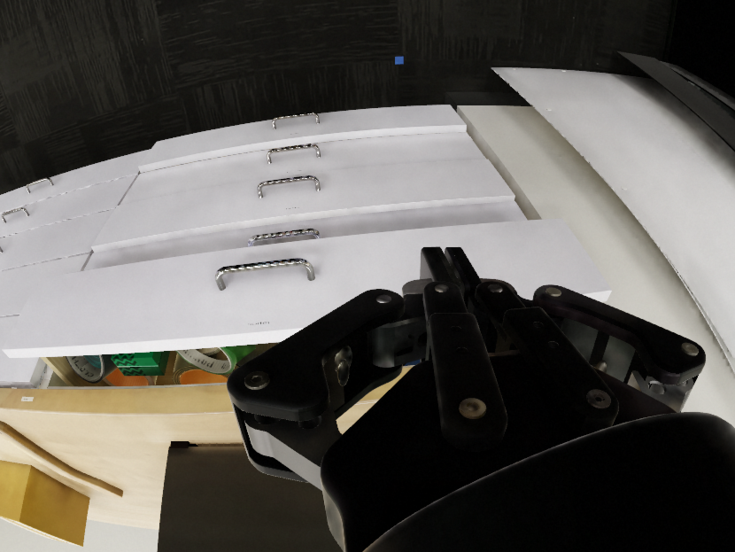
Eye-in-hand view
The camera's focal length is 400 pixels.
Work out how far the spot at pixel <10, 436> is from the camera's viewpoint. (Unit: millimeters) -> ~412 millimeters
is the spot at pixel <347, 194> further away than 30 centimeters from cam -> yes
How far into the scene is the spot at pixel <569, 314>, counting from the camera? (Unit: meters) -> ~0.110 meters
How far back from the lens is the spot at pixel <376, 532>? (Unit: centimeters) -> ~5.3 centimeters
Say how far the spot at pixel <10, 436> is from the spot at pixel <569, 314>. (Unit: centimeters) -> ~73.3 centimeters
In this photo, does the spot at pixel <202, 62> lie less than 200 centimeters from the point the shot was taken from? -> yes
